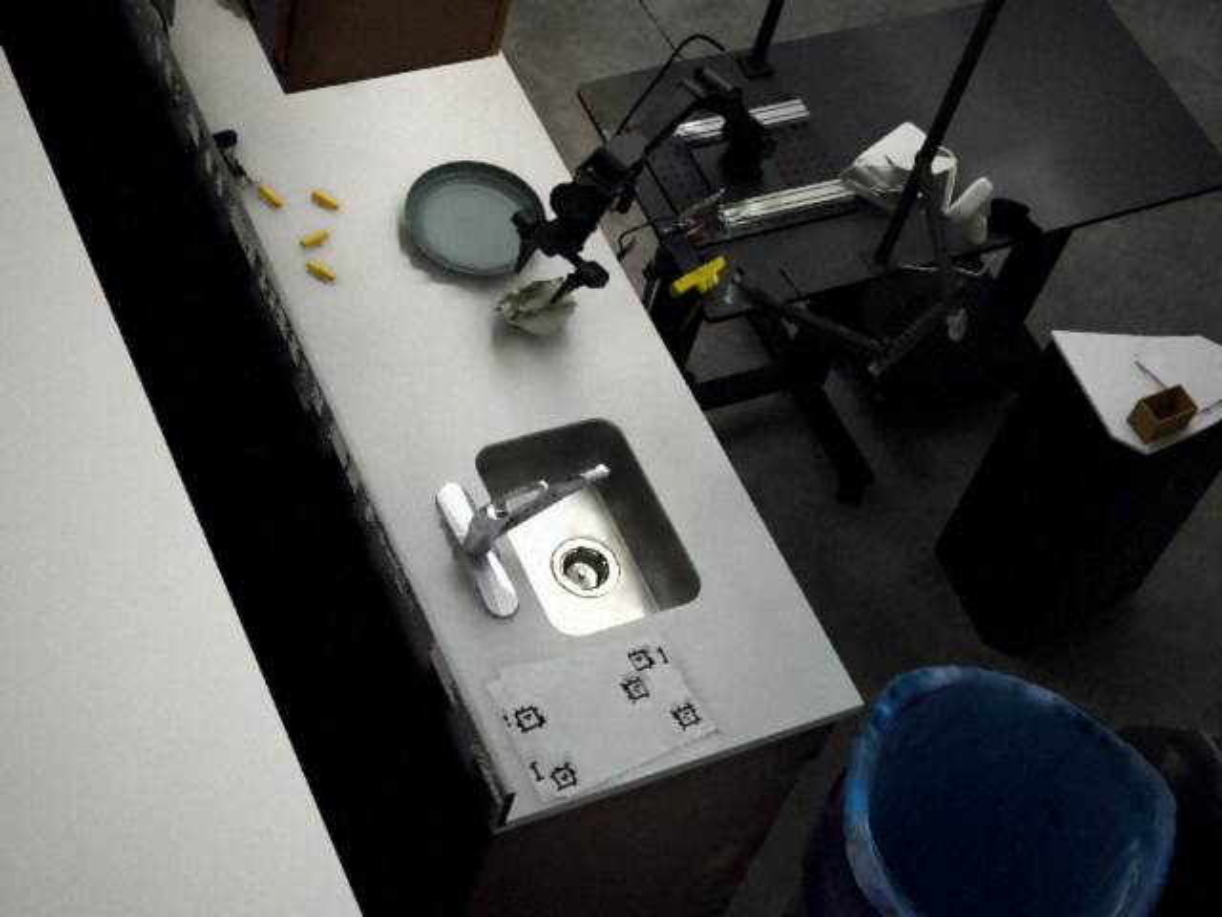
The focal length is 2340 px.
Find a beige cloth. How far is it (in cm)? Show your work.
Location: (529, 310)
Edge pixels: (522, 286), (561, 325)
Apparent size = sqrt((561 - 522)^2 + (325 - 286)^2) = 55 px
Actual size ≈ 9.5 cm
Distance = focal length * actual size / apparent size = 2340 * 9.5 / 55 = 404.2 cm
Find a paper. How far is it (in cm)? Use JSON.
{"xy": [587, 700], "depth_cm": 357.2}
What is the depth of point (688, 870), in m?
3.992
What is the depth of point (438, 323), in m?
3.946
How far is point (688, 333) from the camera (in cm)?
464.7
